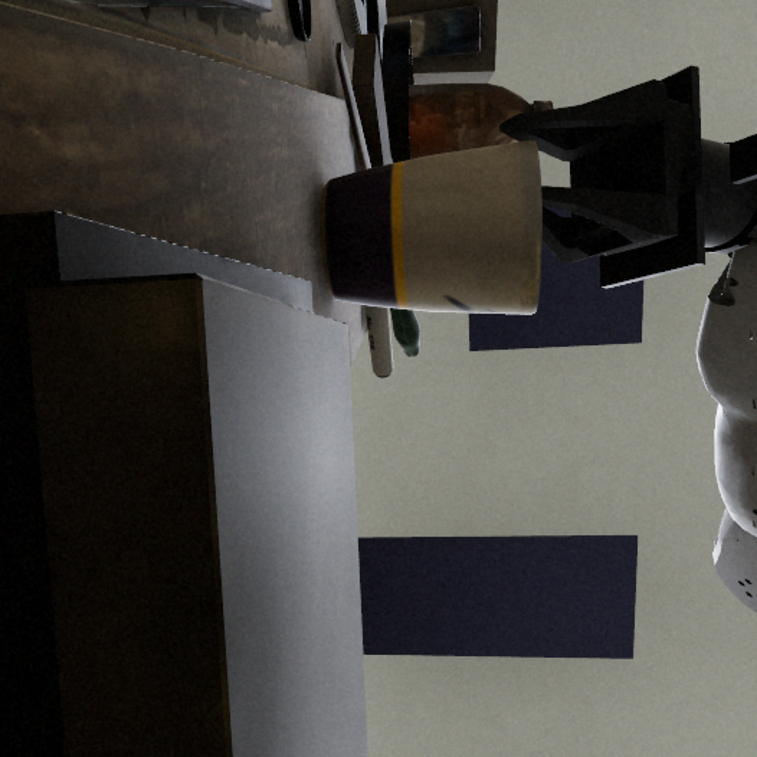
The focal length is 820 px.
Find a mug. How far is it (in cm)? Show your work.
Position in the image: (432, 207)
Opposite edges: (319, 228), (542, 228)
Span in pixels = 542 - 319 = 223 px
Physical span ≈ 10.5 cm
Depth = focal length * physical span / span in pixels = 820 * 10.5 / 223 = 38.6 cm
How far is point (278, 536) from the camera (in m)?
0.109
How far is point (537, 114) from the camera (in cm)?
39.8
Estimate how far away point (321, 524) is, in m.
0.164
